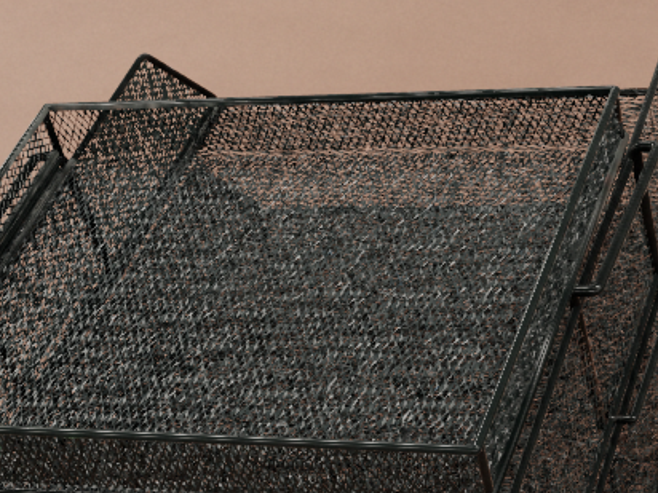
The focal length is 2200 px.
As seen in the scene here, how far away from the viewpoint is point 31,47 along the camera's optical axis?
130.3 cm

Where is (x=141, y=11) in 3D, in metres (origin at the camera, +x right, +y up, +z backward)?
(-0.111, 0.139, -1.305)

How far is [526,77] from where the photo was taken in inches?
44.96

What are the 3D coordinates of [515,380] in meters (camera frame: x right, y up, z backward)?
(0.060, -0.043, -0.711)

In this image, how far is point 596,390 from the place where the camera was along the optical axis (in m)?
0.787

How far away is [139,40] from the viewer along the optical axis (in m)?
1.277

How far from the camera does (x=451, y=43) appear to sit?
118.8 cm

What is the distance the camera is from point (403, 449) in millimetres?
680

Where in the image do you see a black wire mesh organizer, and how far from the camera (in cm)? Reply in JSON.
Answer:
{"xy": [24, 224], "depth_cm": 89.5}

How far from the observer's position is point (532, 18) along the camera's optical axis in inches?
46.79

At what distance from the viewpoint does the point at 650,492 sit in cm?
84.8
